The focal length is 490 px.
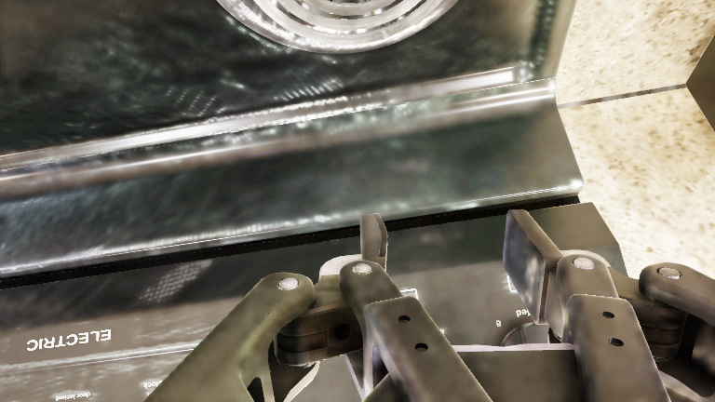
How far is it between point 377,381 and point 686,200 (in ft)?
1.476

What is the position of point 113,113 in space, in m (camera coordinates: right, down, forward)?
(-0.197, -0.070, 0.392)

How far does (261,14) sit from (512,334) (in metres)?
0.258

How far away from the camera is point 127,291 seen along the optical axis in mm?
355

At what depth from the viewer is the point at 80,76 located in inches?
14.07

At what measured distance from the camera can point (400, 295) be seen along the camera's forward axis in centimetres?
11.4

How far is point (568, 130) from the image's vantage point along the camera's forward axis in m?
0.499

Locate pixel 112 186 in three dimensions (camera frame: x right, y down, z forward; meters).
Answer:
(-0.213, -0.013, 0.423)

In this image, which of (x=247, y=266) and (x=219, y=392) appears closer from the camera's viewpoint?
(x=219, y=392)

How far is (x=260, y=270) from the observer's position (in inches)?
13.73

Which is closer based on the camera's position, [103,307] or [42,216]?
[103,307]

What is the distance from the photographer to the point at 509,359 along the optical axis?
96mm

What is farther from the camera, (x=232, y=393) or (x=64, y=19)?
(x=64, y=19)

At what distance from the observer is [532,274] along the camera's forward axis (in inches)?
5.67

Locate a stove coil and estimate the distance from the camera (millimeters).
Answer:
[372, 6], 311 millimeters

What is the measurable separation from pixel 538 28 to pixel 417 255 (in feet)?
0.615

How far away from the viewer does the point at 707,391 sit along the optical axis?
113mm

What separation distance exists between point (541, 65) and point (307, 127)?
19.2cm
